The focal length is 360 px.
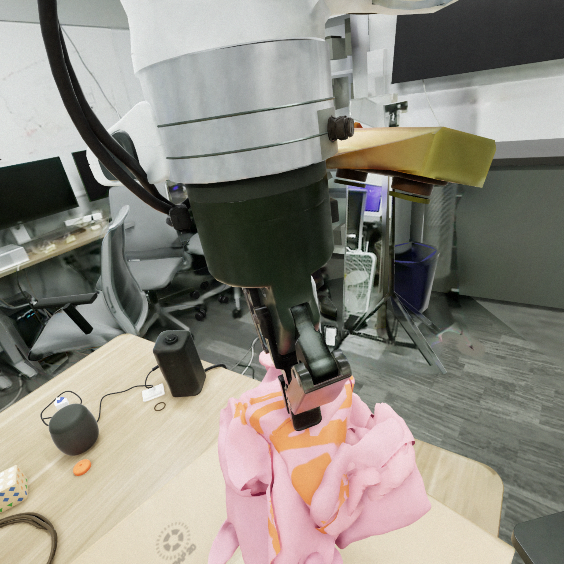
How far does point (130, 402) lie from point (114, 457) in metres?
0.175

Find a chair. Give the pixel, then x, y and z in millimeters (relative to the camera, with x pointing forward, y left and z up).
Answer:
[80,324], at (1606, 907, -190)

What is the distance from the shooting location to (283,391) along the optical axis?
25.3cm

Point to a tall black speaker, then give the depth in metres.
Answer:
(178, 373), 0.945 metres

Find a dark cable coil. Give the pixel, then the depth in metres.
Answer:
[50, 527], 0.700 metres

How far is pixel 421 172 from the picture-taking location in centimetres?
15.7

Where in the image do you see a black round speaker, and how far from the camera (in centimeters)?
(77, 420), 83.1 centimeters

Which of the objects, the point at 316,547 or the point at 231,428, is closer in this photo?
the point at 316,547

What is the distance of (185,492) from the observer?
18.05 inches

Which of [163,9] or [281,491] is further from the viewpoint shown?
[281,491]

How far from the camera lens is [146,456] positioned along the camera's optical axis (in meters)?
0.829

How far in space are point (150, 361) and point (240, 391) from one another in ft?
1.188

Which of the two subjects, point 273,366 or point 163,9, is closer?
point 163,9

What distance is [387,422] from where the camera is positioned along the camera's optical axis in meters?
0.263

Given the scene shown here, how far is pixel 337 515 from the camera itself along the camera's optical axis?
0.244 metres

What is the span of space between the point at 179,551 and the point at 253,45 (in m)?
0.484

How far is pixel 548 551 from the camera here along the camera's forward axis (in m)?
0.498

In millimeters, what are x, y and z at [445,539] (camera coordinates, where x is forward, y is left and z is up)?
(371, -171, -269)

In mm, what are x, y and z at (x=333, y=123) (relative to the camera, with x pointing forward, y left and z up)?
(157, -23, 70)

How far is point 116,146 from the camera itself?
15.1 cm
